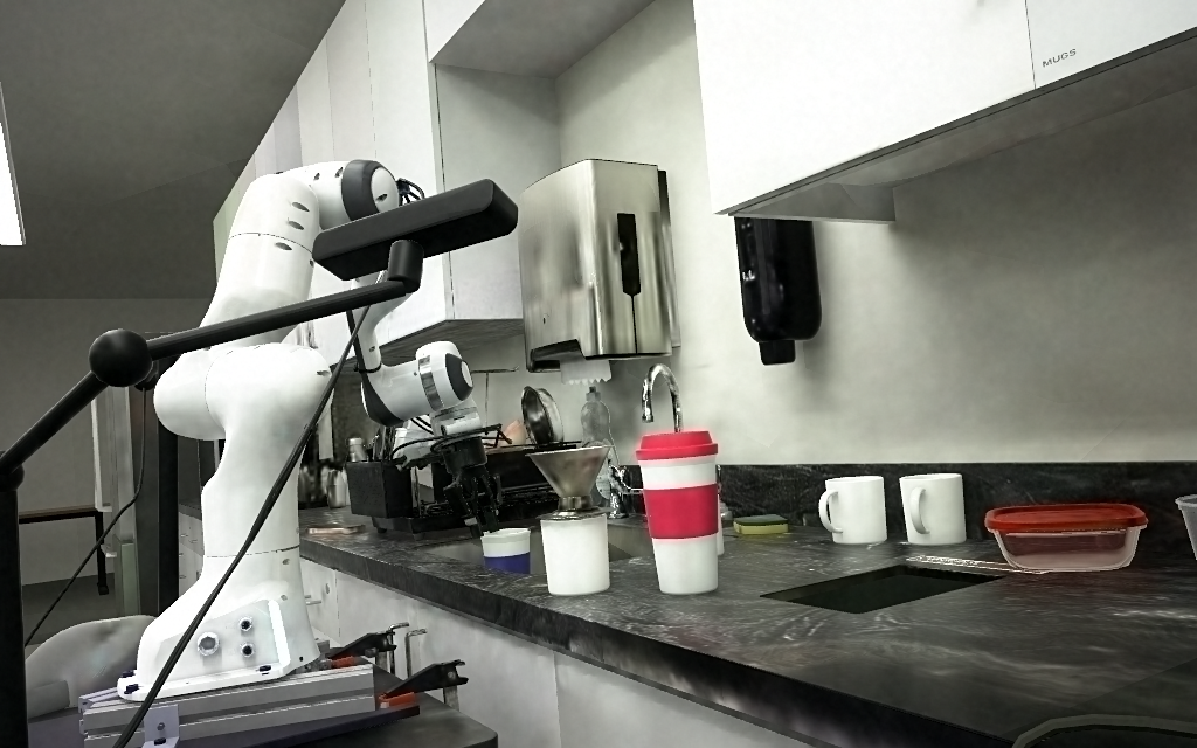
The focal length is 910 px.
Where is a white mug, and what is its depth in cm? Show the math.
Location: (860, 497)
Endpoints: (819, 513), (884, 509)
Size in the image = √((884 - 819)² + (513 - 509)²) = 65 px
Actual size ≈ 9.5 cm
Distance from the camera = focal length · actual size / size in the image = 910 · 9.5 / 65 = 133.0 cm
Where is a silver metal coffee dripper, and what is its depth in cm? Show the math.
Location: (569, 466)
Endpoints: (569, 449), (577, 518)
Size in the image = √((577 - 569)² + (518 - 449)²) = 69 px
Actual size ≈ 8.1 cm
Distance from the camera = focal length · actual size / size in the image = 910 · 8.1 / 69 = 106.8 cm
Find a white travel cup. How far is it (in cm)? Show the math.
Location: (683, 556)
Endpoints: (677, 458), (688, 594)
Size in the image = √((688 - 677)² + (594 - 458)²) = 136 px
Actual size ≈ 15.2 cm
Distance from the camera = focal length · actual size / size in the image = 910 · 15.2 / 136 = 101.7 cm
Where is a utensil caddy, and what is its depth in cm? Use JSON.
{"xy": [392, 490], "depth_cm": 177.9}
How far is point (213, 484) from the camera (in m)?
1.075
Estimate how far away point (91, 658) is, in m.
1.221
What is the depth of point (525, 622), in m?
1.055
